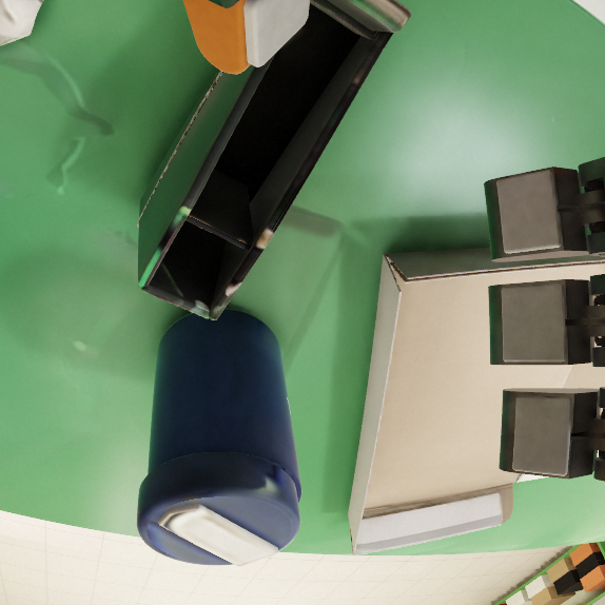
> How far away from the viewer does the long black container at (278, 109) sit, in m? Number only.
0.249
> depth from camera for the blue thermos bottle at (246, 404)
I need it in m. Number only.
0.263
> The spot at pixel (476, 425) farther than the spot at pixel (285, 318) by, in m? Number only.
0.104
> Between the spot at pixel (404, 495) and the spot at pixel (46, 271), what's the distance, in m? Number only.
0.400
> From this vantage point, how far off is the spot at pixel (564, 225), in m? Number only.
0.155
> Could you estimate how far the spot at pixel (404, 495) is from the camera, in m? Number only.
0.500
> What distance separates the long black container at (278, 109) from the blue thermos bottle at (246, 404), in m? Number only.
0.153
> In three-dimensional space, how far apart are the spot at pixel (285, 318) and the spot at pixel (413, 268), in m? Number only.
0.095
